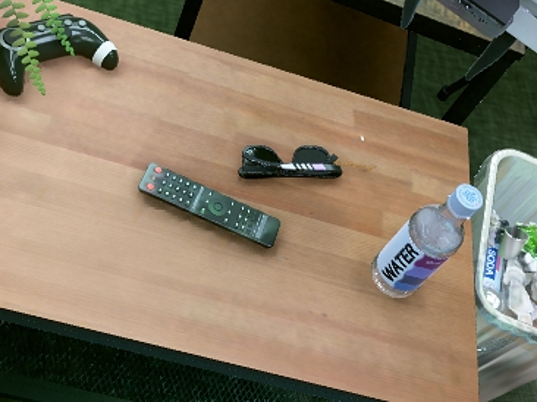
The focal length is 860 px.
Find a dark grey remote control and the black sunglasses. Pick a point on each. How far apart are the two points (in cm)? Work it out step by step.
Dark grey remote control: pixel (258, 231), depth ~ 104.8 cm
Black sunglasses: pixel (324, 165), depth ~ 113.4 cm
Gap across the image ~ 12.0 cm
Depth gap = 113.4 - 104.8 = 8.6 cm
Total distance = sqrt(gap across the image**2 + depth gap**2) = sqrt(12.0**2 + 8.6**2) = 14.8 cm
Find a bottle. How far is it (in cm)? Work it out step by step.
Pixel: (446, 232)
Edges: (402, 227), (439, 265)
Apparent size = sqrt((439 - 402)**2 + (265 - 227)**2) = 53 px
Real size ~ 6.1 cm
Distance = focal length * real size / apparent size = 860 * 6.1 / 53 = 99.0 cm
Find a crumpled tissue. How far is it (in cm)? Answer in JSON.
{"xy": [517, 294], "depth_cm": 138.1}
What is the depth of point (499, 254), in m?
1.436
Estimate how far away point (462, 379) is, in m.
1.049
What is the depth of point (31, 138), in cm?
104.1
